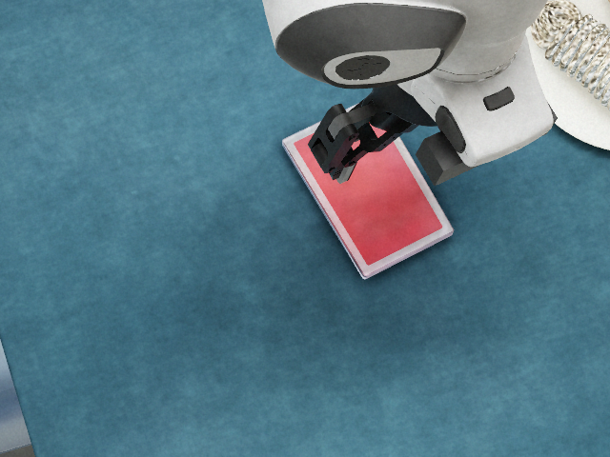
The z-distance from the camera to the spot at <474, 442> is 1.31 m.
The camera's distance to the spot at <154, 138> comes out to 1.37 m.
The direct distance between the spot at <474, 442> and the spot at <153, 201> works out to 0.31 m.
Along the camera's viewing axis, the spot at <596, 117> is 1.39 m out.
